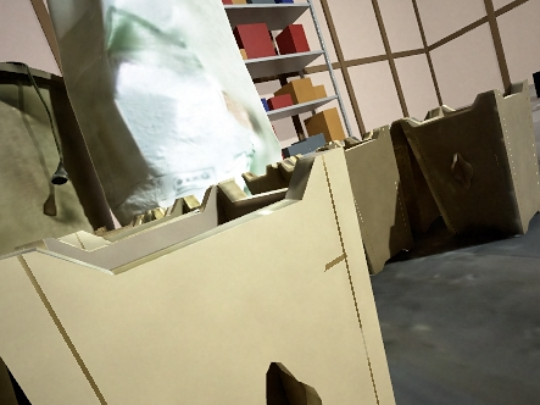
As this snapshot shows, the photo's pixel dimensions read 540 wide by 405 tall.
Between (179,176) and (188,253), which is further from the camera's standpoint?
(179,176)

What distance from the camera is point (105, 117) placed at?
60.0cm

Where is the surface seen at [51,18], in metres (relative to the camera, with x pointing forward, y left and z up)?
(0.627, 0.429, 0.362)

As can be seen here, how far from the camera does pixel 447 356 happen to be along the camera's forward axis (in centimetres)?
17.7

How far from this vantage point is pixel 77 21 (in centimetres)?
60.0

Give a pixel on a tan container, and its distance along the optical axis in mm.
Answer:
(100,340), 60 mm

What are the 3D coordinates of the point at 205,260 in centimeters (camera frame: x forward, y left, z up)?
(7.2, 1.5, -1.3)

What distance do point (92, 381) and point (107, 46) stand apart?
63.0cm

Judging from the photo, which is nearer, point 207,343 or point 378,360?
point 207,343

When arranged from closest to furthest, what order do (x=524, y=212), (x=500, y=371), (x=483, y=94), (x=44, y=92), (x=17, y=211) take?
(x=500, y=371) → (x=483, y=94) → (x=524, y=212) → (x=17, y=211) → (x=44, y=92)

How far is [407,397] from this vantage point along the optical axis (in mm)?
161

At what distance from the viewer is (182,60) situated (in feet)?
2.073

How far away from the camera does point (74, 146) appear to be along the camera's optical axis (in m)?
0.718

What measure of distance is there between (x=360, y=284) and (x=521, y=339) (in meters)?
0.144

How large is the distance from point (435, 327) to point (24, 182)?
2.298 feet

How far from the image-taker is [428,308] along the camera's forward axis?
0.743ft

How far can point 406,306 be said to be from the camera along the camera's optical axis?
23.8cm

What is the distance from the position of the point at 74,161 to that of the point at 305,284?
2.521ft
